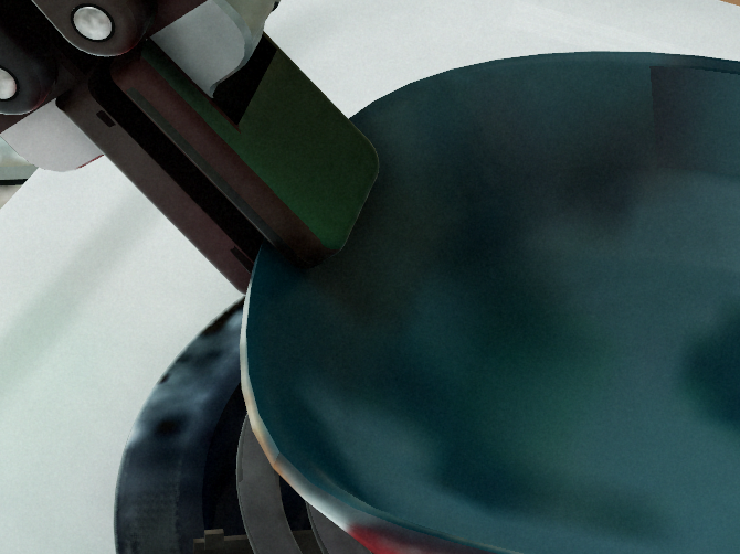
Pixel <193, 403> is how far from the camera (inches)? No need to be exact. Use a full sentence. The distance from the camera to pixel <193, 403> is 25 inches.
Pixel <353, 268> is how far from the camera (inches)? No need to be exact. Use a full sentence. The distance from the camera to pixel <353, 268> is 18 inches.
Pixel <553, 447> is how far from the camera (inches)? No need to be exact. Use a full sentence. The distance from the camera to pixel <553, 447> is 18 inches.
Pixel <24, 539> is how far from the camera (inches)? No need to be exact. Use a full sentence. The distance from the camera to pixel <24, 539> is 24 inches.
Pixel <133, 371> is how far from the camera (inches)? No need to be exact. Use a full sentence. The distance from the camera to pixel <133, 371> is 26 inches.
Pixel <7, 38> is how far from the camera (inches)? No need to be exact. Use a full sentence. The distance from the camera to pixel <7, 38> is 17 inches.
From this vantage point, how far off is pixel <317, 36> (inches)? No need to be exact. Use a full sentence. The image puts pixel <317, 36> at a depth of 29 inches.
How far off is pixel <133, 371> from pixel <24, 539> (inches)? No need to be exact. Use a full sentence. In the real scene, pixel <24, 539> and pixel <133, 371> are separated by 2 inches, point to point.
